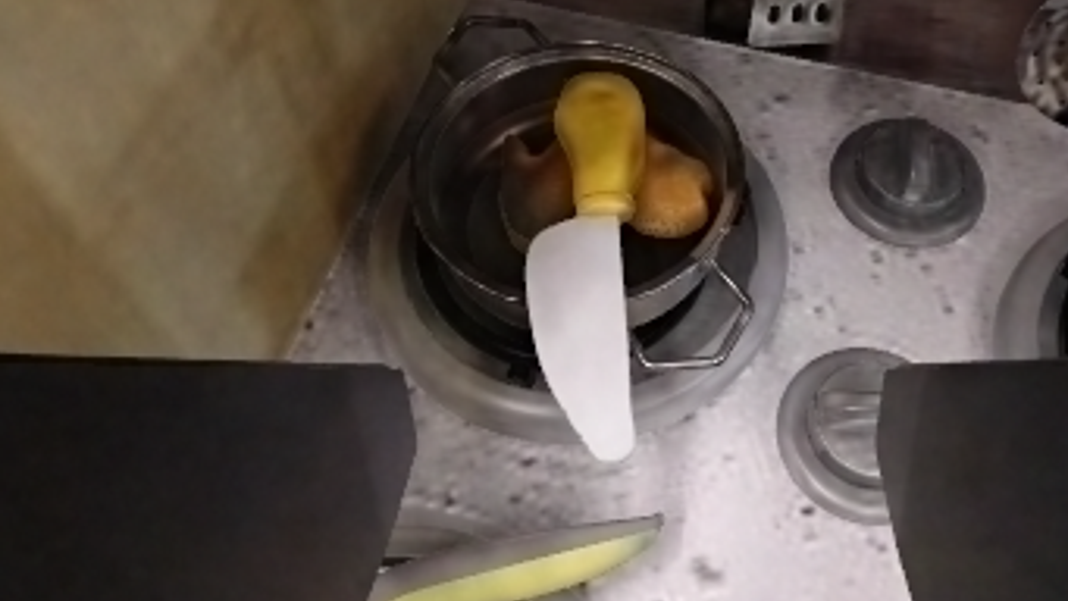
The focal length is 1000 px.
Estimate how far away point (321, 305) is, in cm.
31.7
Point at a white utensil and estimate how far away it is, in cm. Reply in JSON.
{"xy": [584, 277], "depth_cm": 26.6}
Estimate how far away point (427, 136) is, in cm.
29.7
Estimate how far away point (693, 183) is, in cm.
29.9
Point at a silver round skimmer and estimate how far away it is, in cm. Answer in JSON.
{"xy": [1038, 67], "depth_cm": 33.2}
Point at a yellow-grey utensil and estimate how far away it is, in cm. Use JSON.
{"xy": [487, 574], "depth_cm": 23.9}
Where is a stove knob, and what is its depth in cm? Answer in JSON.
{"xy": [922, 167], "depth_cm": 32.9}
